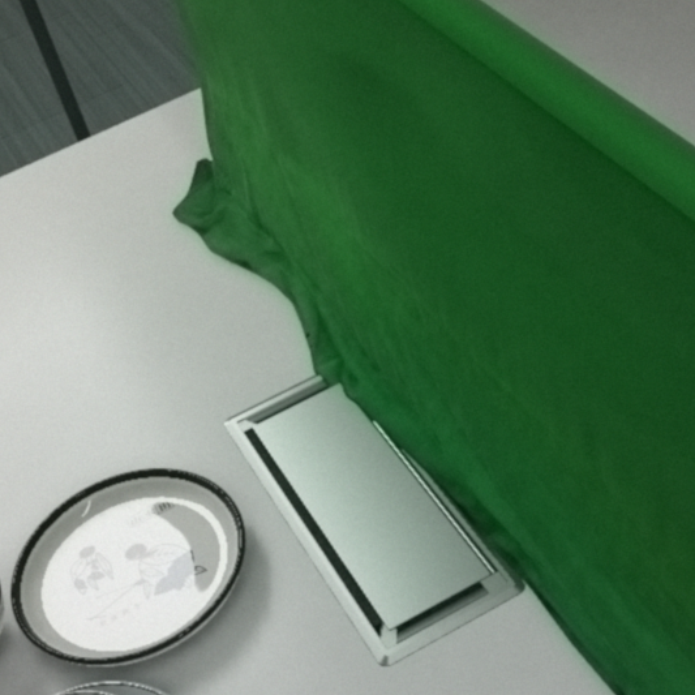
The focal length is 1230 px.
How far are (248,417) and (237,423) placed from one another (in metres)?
0.01

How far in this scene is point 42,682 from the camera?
899 millimetres

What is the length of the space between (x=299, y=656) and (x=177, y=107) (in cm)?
80.2

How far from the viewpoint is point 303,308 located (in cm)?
114.5

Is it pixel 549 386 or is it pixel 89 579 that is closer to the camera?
pixel 549 386

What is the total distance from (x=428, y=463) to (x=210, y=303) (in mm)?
321

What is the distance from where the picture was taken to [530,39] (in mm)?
625

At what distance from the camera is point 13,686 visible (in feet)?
2.96

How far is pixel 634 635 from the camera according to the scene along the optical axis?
741 millimetres

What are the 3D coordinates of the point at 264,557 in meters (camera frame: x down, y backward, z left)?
(0.162, -0.945, 0.065)

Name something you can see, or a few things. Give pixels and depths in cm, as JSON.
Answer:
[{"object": "green backdrop board", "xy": [652, 354], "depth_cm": 59.1}, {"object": "metal hatch", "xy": [402, 527], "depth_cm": 93.6}, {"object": "white plate", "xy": [93, 592], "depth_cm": 93.9}]

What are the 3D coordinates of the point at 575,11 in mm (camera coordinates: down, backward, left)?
(-384, -1452, -262)

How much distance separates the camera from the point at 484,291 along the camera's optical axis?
75.8cm

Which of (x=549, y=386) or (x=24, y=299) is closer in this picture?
(x=549, y=386)

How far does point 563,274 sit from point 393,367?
1.126 ft

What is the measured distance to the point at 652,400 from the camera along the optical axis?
0.61 metres

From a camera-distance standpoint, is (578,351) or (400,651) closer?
(578,351)

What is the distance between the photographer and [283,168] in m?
1.07
